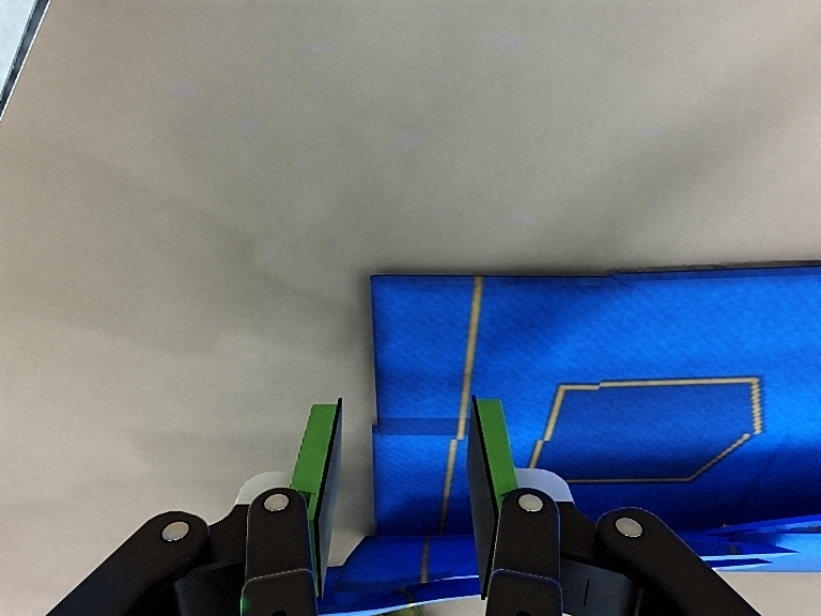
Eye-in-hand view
Which side would I find the spot at <468, 521> on relative to my fingers, left or right?
(A) right
(B) left
Answer:
(A) right
In the end effector's frame, what's the up/down move from the current aim to the spot at <468, 521>?
(A) 0.091 m down
(B) 0.091 m up
Answer:
(A) 0.091 m down
If the gripper moves 0.06 m in the direction it points, is it still short of the spot at <107, 419>, or not?
(A) Yes
(B) No
Answer:
(B) No
Up or down in the image to point at the spot at <809, 462>?
(A) up
(B) down
Answer:
(B) down
Quick check: fingertips to the spot at <809, 462>, along the approach axis, how far?
(A) 0.042 m
(B) 0.024 m
Answer:
(A) 0.042 m
